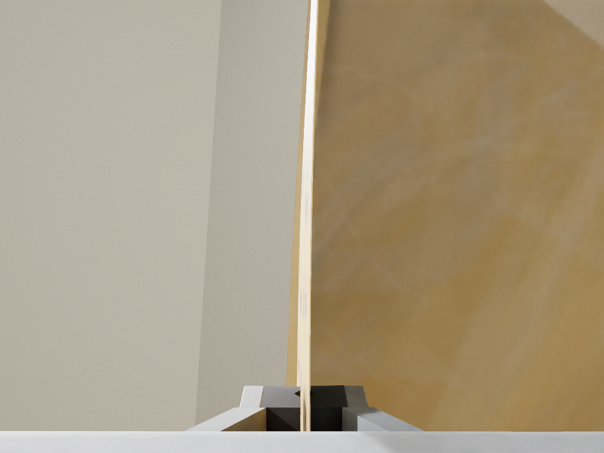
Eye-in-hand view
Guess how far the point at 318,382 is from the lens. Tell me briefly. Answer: It's about 33.8 cm away.
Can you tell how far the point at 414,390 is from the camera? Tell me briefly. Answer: It's about 35.8 cm away.
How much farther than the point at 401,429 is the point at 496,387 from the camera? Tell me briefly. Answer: That's about 22.8 cm.
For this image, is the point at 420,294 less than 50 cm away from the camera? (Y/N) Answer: Y
